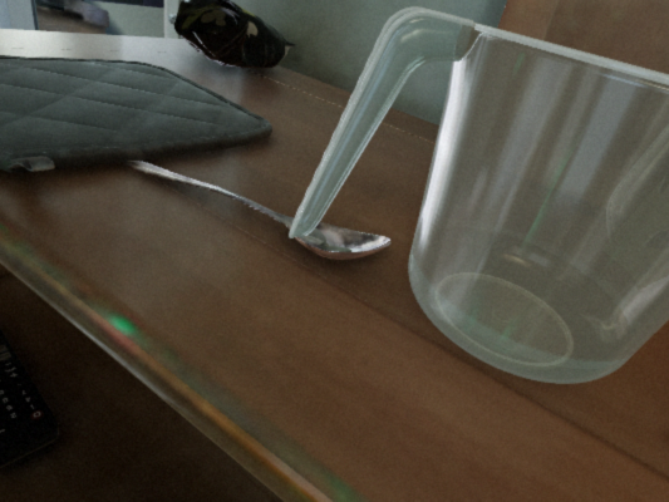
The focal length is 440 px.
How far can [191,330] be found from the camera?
17.0 cm

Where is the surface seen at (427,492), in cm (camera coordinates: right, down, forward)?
(2.8, 7.4, 13.3)

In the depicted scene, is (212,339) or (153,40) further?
(153,40)

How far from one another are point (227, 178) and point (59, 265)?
0.125 meters

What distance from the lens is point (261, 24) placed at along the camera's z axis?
573mm

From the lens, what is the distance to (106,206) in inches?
9.16

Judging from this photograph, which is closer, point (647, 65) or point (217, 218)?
point (217, 218)

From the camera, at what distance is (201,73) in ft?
1.709

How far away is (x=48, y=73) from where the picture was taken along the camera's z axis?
0.362 meters

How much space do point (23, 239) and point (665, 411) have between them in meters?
0.290

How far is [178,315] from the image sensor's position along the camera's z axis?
6.92 inches

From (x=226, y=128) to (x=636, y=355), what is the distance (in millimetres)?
307

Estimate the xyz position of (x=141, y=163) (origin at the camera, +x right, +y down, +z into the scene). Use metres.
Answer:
(-0.120, -0.054, 0.277)

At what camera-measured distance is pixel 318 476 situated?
132 mm

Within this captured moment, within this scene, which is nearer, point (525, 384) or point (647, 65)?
point (525, 384)

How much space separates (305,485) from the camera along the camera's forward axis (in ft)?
0.434

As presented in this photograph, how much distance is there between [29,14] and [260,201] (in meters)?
1.450
